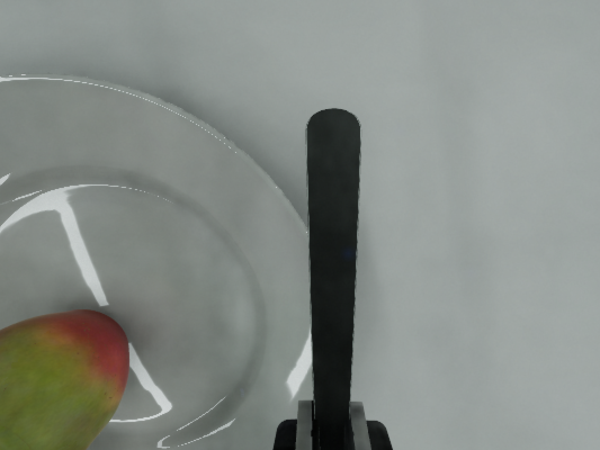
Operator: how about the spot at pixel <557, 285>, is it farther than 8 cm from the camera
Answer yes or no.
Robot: Yes
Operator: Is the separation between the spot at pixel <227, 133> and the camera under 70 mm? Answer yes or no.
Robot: No
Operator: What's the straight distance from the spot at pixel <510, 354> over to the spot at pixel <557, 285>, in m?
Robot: About 0.054 m
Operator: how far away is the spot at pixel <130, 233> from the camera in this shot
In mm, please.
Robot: About 158 mm
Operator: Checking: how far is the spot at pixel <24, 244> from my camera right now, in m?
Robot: About 0.162 m
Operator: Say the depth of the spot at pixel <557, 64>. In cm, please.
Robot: About 14.3 cm
